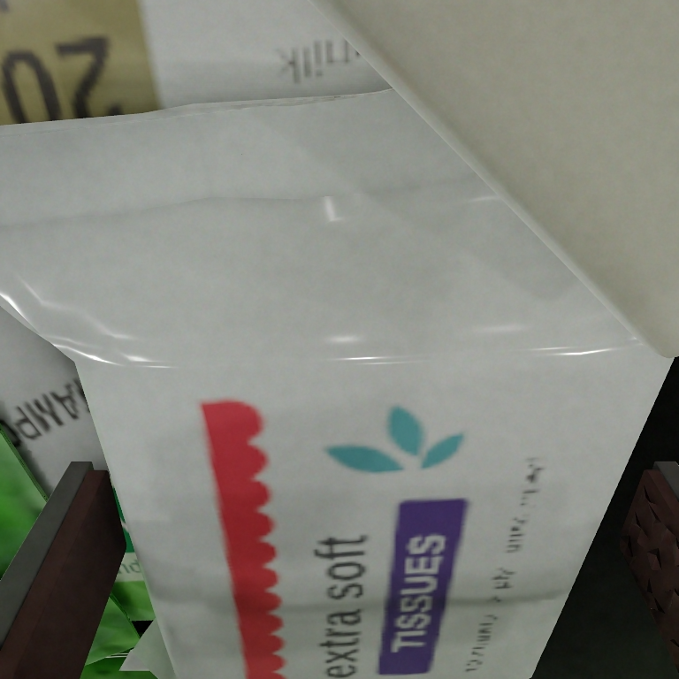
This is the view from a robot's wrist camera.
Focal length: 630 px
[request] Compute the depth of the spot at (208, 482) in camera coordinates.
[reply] 0.084 m
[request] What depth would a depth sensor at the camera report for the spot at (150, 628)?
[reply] 0.141 m
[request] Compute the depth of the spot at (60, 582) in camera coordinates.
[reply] 0.088 m
